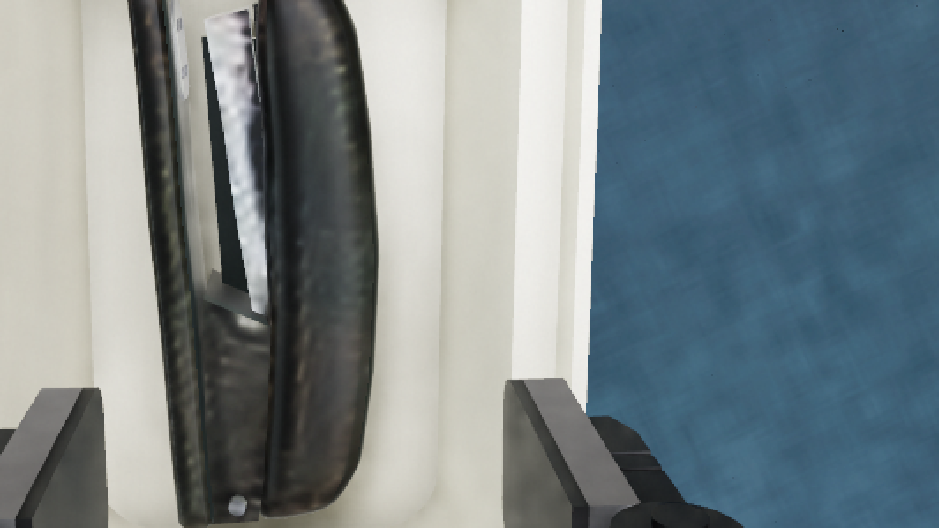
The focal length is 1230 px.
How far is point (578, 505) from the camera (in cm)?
11.6
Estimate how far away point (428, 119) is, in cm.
27.8
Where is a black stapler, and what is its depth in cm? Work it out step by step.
Pixel: (297, 355)
Edges: (243, 7), (291, 517)
Size in the image = √((291 − 243)² + (517 − 7)²) = 512 px
Actual size ≈ 10.8 cm
Distance = focal length × actual size / size in the image = 1230 × 10.8 / 512 = 25.9 cm
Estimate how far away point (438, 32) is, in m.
0.275
